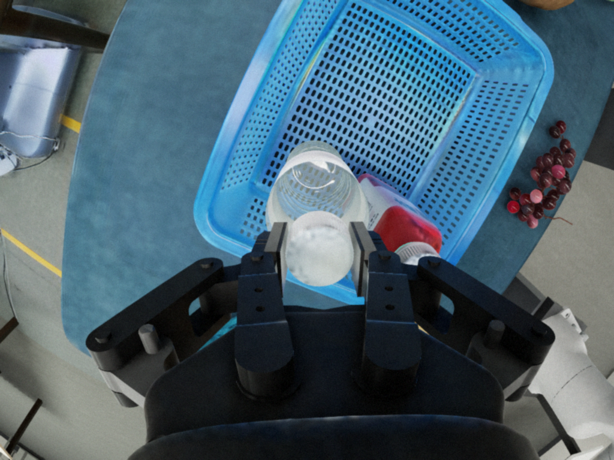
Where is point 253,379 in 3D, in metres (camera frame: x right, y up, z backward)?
(-0.010, -0.029, -0.053)

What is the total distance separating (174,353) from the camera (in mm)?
77

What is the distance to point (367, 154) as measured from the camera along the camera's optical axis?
1.165ft

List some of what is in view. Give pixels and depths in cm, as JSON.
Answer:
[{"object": "grapes", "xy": [556, 171], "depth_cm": 29.2}, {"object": "blue basket", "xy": [529, 69], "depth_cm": 23.3}]

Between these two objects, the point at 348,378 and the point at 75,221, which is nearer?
the point at 348,378

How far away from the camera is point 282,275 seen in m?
0.129

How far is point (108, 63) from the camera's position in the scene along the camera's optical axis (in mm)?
300

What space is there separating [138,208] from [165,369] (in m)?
0.368

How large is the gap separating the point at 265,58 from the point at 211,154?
93 mm

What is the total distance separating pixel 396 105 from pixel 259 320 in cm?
32.5

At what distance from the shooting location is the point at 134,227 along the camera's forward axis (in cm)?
38.8

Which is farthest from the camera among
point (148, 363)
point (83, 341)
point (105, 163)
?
point (83, 341)

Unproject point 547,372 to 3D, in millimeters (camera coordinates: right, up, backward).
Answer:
(424, -252, -380)

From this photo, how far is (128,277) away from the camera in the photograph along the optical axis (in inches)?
16.52

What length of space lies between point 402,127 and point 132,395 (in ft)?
1.190

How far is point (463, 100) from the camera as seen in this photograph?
0.321m

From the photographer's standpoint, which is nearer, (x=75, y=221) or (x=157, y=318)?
(x=157, y=318)

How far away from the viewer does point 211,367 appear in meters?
0.063
